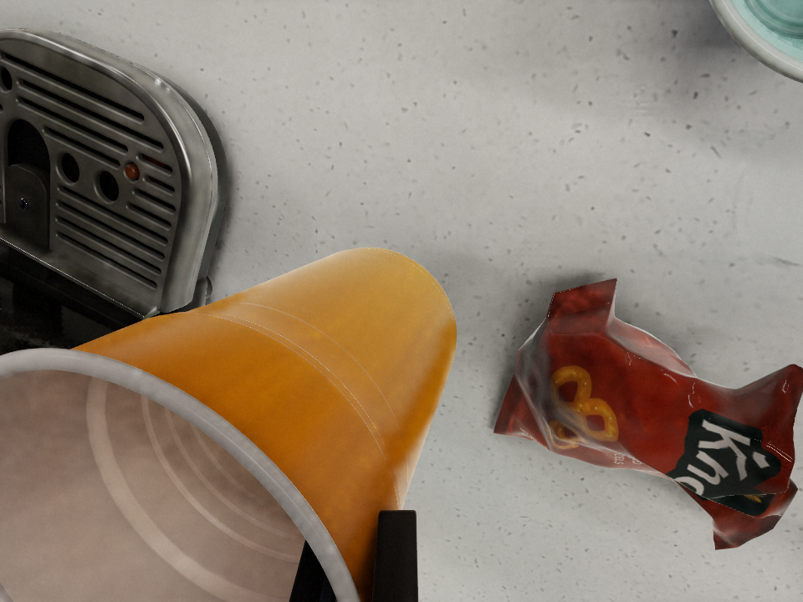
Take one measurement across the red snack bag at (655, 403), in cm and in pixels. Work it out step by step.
Actual size ~ 12.2 cm
Edge pixels: (529, 337), (790, 475)
Size in pixels = sqrt((790 - 529)**2 + (475 - 337)**2) = 295 px
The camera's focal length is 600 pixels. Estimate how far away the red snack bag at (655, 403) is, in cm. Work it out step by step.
Distance = focal length * actual size / size in pixels = 600 * 12.2 / 295 = 24.8 cm
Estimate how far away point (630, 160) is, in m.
0.284
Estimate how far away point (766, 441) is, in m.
0.218
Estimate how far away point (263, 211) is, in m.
0.376
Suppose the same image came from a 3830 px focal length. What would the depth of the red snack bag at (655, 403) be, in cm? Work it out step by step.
Distance = focal length * actual size / size in pixels = 3830 * 12.2 / 295 = 158.4 cm
